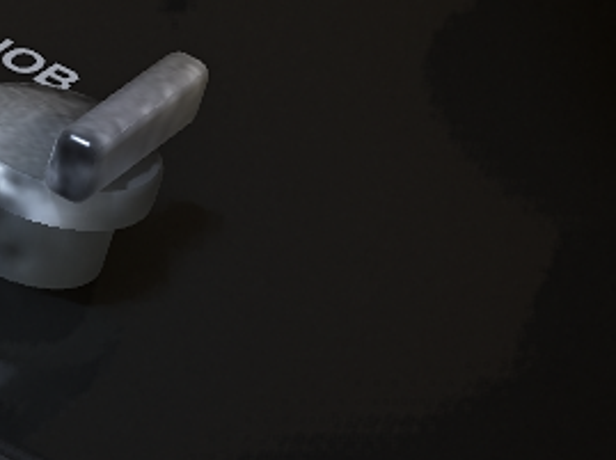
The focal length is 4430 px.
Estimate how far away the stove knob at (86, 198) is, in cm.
81.0
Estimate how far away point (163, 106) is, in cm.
77.2
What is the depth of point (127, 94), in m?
0.769
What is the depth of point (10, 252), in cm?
77.1
